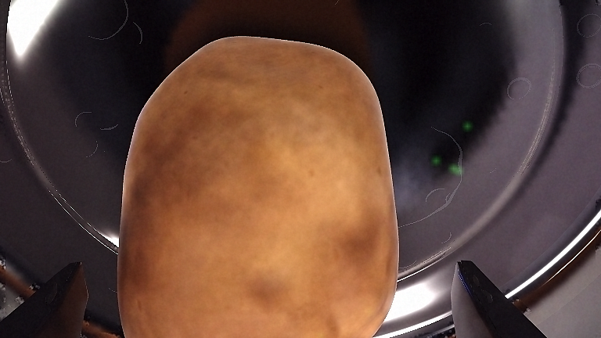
How far the fingers are from the surface at (572, 326)? Measure in centimetres. Round it.
=> 9cm
Along the approach direction, how far is the surface at (66, 180) past the fingertips? Measure in centimetres. Round it.
=> 4cm
Measure the gap from the fingertips to the surface at (486, 186). Measure in centimetres. Round it.
=> 7cm
Where does the surface at (66, 180) sit laterally compared with the fingertips? Measure in centimetres. Round it.
=> left: 5cm
